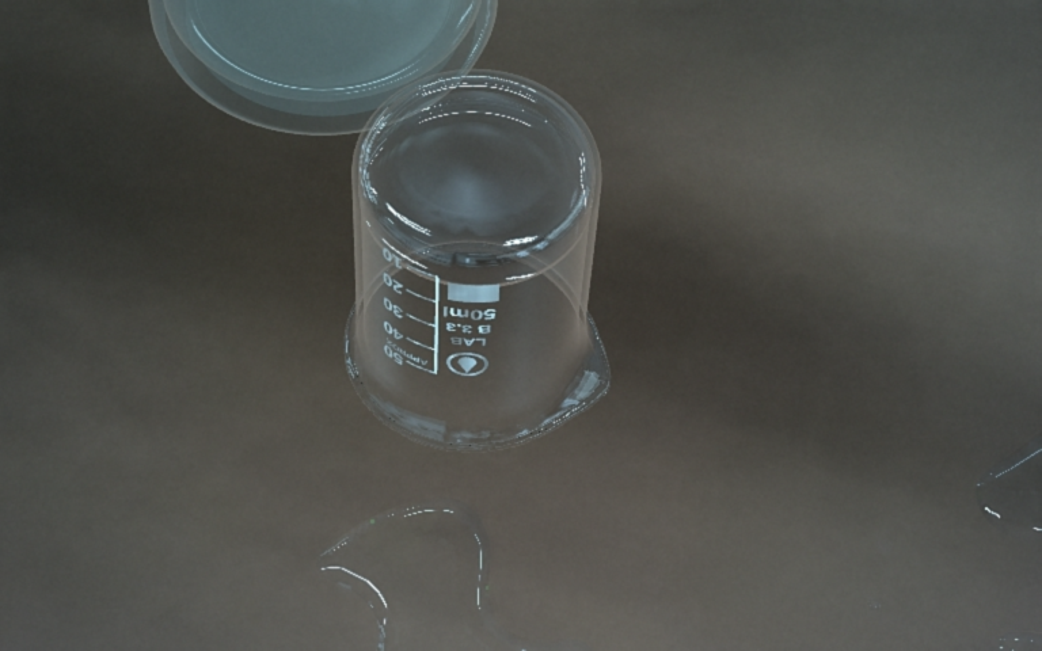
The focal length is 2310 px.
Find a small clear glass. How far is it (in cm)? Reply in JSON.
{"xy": [433, 221], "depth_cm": 38.8}
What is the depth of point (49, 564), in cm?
41.6
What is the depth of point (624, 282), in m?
0.46
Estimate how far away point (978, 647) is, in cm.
41.4
